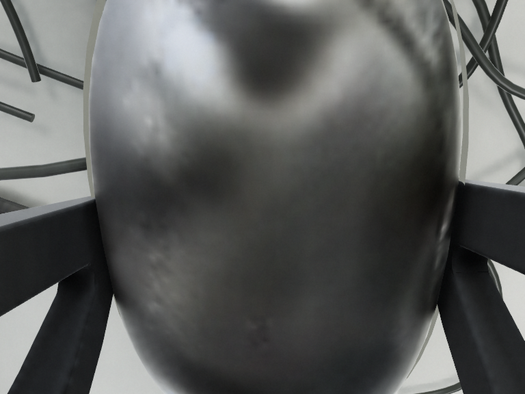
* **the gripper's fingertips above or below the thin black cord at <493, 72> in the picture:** below
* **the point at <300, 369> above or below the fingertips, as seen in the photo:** below
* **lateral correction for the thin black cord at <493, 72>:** 5.4cm to the right
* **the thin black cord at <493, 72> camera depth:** 13.1cm
